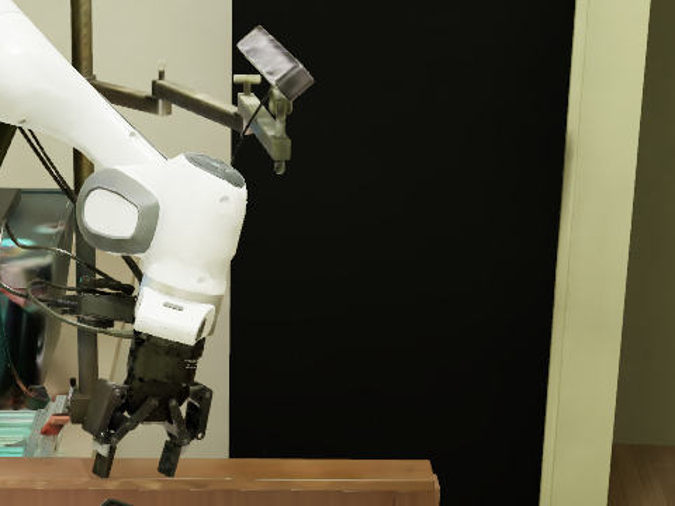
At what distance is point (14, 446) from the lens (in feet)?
7.496

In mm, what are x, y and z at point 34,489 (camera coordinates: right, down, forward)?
(-399, 312, 2140)

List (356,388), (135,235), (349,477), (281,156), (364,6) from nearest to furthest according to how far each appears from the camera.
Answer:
(135,235) < (281,156) < (349,477) < (364,6) < (356,388)

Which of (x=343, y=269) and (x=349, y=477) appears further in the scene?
(x=343, y=269)

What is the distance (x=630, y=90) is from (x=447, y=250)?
510 millimetres

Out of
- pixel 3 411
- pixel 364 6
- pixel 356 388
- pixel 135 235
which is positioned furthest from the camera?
pixel 356 388

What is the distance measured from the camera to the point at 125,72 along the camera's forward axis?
11.187 feet

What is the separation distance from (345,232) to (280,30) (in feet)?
1.492

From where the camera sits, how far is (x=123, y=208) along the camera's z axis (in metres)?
1.675

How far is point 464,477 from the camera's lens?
3.645 m

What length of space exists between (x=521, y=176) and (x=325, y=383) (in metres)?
0.630

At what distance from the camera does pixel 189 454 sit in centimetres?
367.2

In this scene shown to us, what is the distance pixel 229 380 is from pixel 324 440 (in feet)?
0.825

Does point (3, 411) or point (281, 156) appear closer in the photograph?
point (281, 156)

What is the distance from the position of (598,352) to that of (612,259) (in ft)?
0.697

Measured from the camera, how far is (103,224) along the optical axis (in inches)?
66.41

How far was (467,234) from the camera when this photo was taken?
11.390 ft

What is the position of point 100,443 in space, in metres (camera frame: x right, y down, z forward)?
(-0.245, 0.197, 1.684)

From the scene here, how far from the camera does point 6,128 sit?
8.009 feet

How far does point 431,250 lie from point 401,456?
48.5cm

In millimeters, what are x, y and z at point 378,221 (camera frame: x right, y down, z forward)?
(88, -67, 3472)

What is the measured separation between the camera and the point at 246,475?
2.127 m

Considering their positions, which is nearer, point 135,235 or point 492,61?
point 135,235
